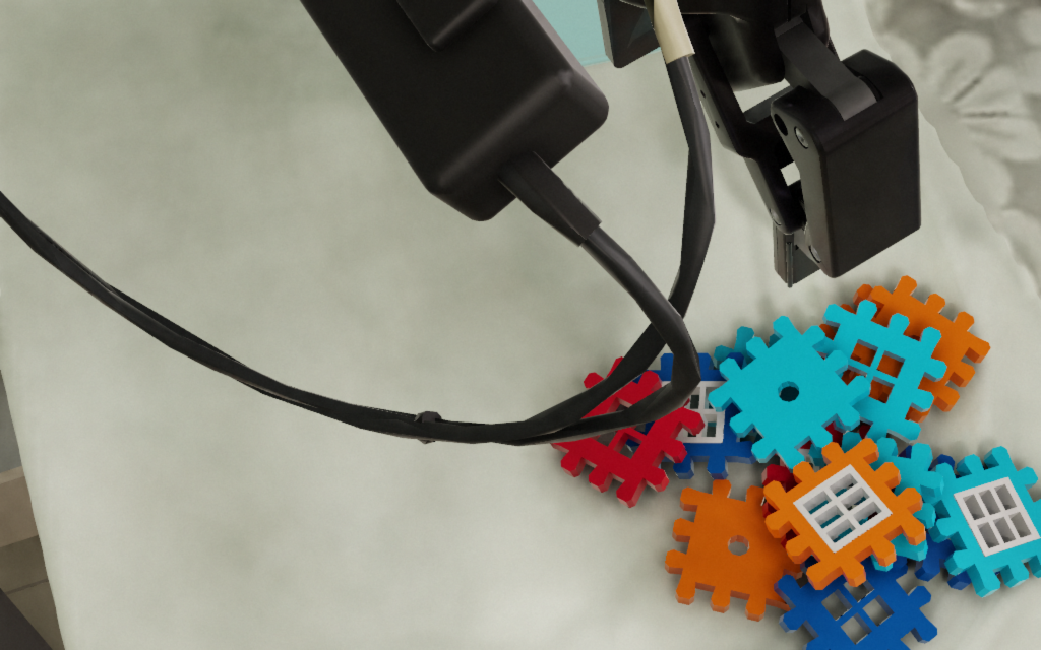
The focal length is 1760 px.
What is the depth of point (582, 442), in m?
0.648
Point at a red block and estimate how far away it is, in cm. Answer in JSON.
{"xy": [653, 449], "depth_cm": 63.9}
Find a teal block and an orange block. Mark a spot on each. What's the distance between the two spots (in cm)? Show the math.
Teal block: at (813, 375), depth ≈ 63.4 cm
Orange block: at (876, 539), depth ≈ 59.9 cm
Offset in the image plane ≈ 5.7 cm
Depth offset = 63.4 - 59.9 = 3.5 cm
Total distance = √(offset in the image plane² + depth offset²) = √(5.7² + 3.5²) = 6.7 cm
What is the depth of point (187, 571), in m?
0.640
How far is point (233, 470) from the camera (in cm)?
65.9
